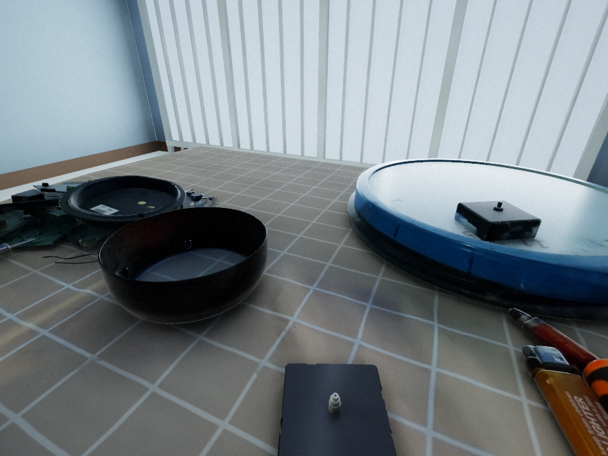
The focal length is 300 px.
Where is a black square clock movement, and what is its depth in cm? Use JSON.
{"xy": [324, 437], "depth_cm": 14.5}
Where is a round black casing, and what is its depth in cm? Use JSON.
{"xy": [162, 278], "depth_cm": 27.3}
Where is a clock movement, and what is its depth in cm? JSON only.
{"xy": [497, 220], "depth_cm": 25.8}
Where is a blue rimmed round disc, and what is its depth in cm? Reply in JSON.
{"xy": [599, 226], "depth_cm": 29.8}
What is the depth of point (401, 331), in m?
0.23
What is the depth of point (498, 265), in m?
0.24
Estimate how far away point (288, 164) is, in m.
0.66
